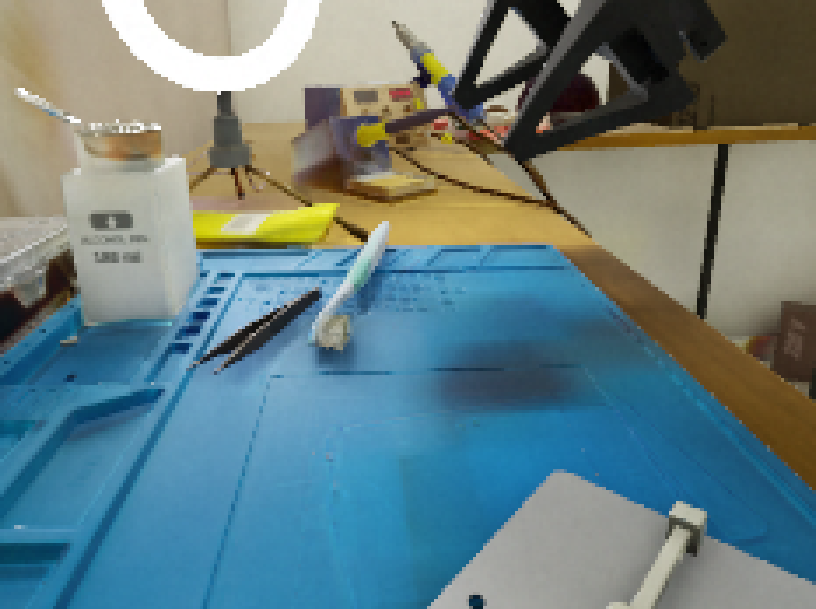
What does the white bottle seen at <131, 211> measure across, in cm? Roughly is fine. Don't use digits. Six centimetres.
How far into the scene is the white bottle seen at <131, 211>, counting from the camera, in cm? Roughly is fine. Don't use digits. Thirty centimetres.
